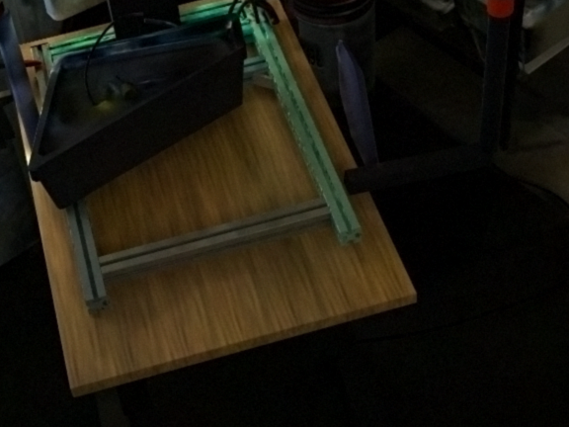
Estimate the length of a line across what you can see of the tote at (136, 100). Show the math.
Real size ≈ 23.8 cm
Edge pixels: (103, 43), (165, 149)
Apparent size = √((165 - 103)² + (149 - 43)²) = 123 px
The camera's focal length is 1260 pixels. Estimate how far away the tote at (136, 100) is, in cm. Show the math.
Depth = focal length × real size / apparent size = 1260 × 23.8 / 123 = 243.8 cm
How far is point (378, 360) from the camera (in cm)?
308.8
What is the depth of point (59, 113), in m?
2.340
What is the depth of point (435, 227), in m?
3.364
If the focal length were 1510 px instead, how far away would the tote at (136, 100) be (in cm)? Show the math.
Depth = focal length × real size / apparent size = 1510 × 23.8 / 123 = 292.2 cm
